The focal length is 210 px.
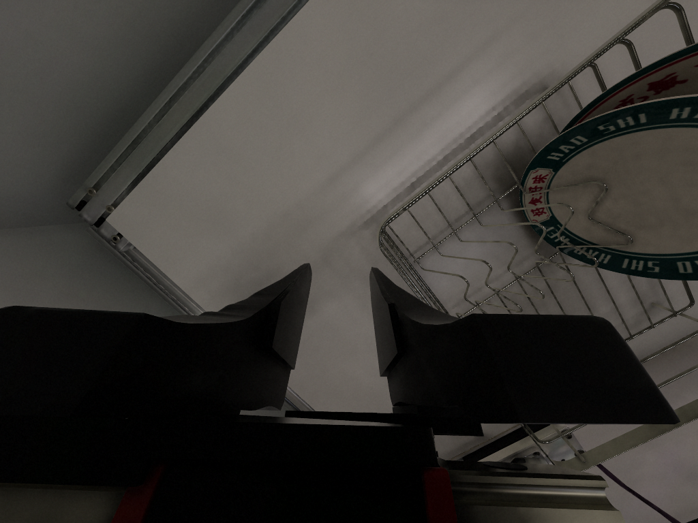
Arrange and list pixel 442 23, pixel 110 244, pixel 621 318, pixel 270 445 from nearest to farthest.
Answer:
pixel 270 445 < pixel 442 23 < pixel 621 318 < pixel 110 244

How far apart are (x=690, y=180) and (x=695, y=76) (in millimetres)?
73

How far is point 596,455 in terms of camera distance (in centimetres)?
26.7

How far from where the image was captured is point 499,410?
28mm

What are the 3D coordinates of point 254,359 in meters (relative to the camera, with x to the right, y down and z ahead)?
(-0.030, 0.031, 0.069)

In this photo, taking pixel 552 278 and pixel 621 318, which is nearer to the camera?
pixel 552 278

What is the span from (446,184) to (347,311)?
228 millimetres

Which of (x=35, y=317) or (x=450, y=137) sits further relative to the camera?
(x=450, y=137)

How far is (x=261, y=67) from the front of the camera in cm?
24.8

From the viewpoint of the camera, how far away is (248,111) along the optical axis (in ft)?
0.853

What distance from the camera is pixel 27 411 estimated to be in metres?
0.023

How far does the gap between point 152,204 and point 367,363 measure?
39.1 centimetres

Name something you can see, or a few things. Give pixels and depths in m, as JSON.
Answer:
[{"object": "silver wire dish rack", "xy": [638, 20], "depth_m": 0.146}]

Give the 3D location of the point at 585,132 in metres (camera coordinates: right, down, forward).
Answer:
(0.206, -0.112, 0.187)

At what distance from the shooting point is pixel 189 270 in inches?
12.38

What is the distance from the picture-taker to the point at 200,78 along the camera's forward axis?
262mm

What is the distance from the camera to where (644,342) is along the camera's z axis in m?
0.349

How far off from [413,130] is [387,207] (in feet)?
0.317
